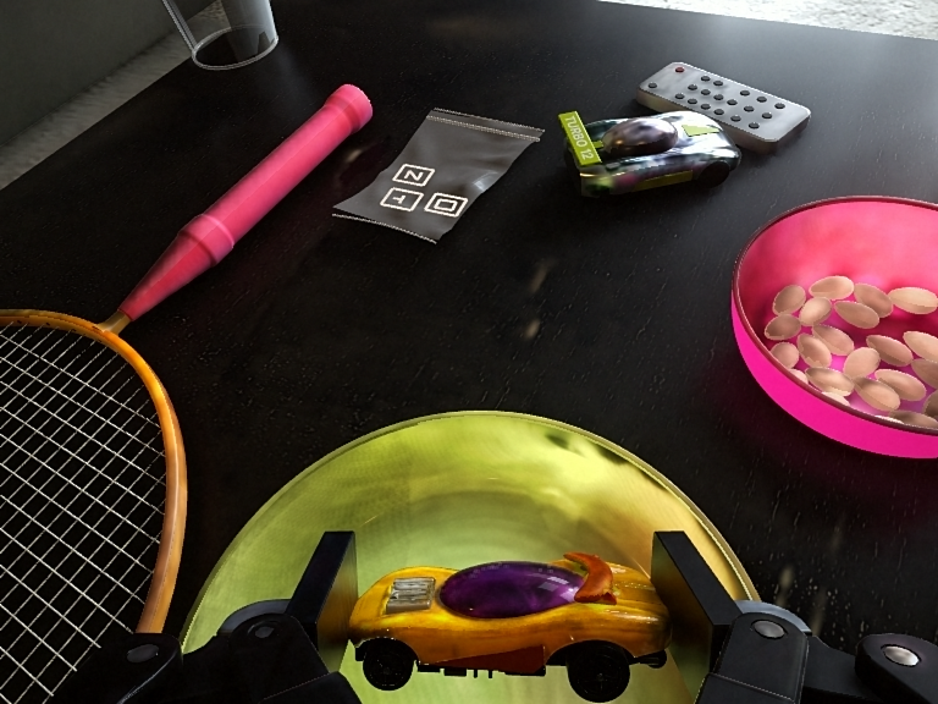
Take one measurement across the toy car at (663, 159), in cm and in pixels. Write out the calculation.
True size ≈ 9.5 cm
Opposite edges: (564, 159), (739, 159)
Apparent size = 739 − 564 = 175 px
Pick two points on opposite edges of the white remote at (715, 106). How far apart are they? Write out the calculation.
True size ≈ 10.1 cm
Opposite edges: (644, 80), (795, 135)
Apparent size = √((795 − 644)² + (135 − 80)²) = 161 px
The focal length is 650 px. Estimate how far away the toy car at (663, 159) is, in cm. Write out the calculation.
Distance from the camera = focal length × true size / apparent size = 650 × 9.5 / 175 = 35.3 cm
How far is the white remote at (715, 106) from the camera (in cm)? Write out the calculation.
Distance from the camera = focal length × true size / apparent size = 650 × 10.1 / 161 = 40.8 cm
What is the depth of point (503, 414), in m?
0.24
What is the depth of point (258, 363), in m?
0.32
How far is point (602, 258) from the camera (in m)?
0.34
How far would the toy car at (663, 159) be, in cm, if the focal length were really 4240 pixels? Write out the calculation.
Distance from the camera = focal length × true size / apparent size = 4240 × 9.5 / 175 = 230.2 cm
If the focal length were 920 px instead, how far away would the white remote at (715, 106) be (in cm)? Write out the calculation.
Distance from the camera = focal length × true size / apparent size = 920 × 10.1 / 161 = 57.7 cm
